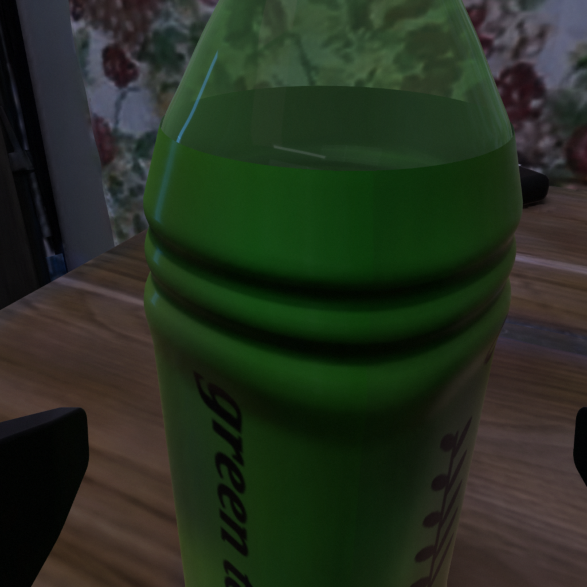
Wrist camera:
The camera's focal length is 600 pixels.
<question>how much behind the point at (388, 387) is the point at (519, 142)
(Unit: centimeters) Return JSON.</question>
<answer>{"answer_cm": 46.4}</answer>
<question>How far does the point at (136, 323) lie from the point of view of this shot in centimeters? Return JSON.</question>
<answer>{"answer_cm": 33.9}</answer>
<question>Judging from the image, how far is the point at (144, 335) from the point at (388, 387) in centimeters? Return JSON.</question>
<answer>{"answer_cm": 26.1}</answer>
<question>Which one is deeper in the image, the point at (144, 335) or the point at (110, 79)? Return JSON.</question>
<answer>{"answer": "point at (110, 79)"}</answer>
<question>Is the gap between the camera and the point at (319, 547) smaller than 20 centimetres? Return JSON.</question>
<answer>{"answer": true}</answer>
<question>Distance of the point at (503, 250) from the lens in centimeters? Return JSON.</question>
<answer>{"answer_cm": 9.5}</answer>
